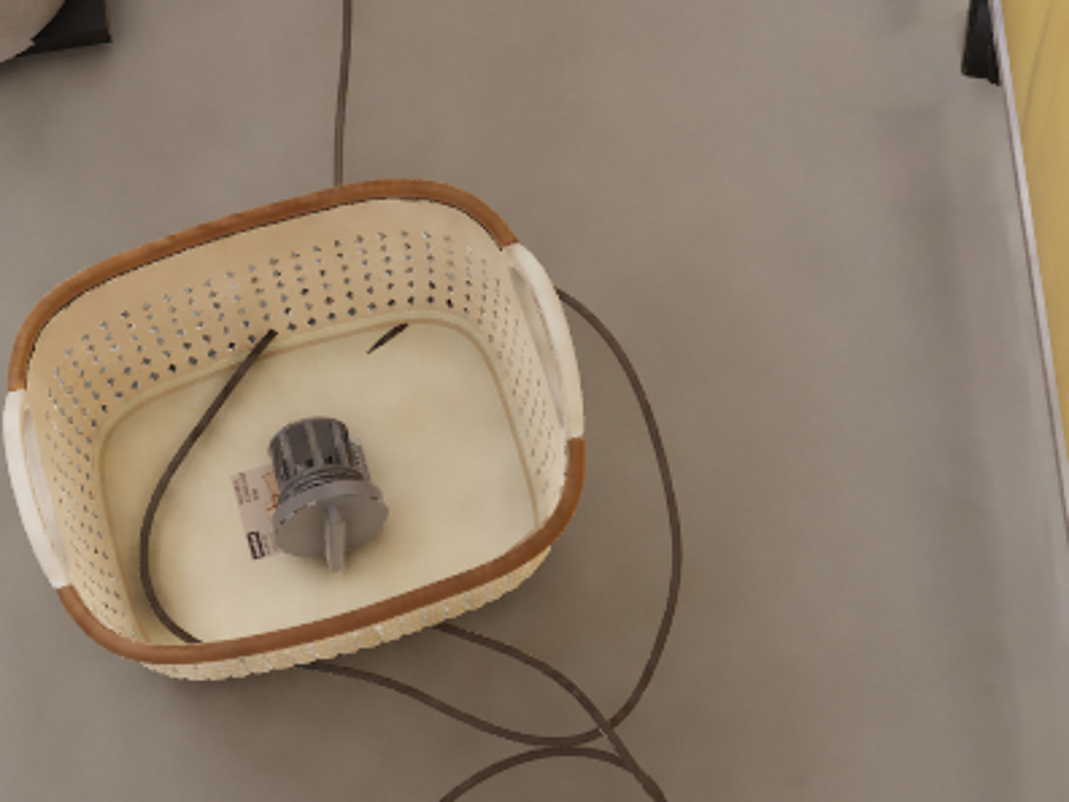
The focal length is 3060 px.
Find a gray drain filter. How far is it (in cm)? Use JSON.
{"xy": [298, 527], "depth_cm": 169.5}
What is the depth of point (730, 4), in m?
1.843
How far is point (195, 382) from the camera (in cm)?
178.5
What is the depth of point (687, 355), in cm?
176.2
